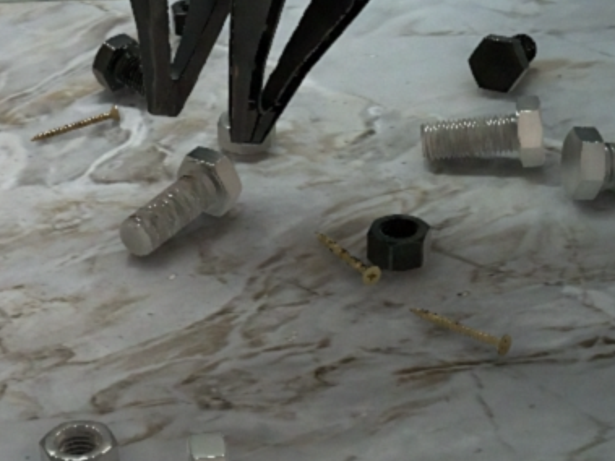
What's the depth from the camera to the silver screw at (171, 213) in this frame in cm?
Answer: 62.3 cm
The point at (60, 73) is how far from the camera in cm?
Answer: 76.5 cm
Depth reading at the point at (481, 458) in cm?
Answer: 51.8 cm
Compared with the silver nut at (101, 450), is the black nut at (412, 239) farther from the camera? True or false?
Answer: True
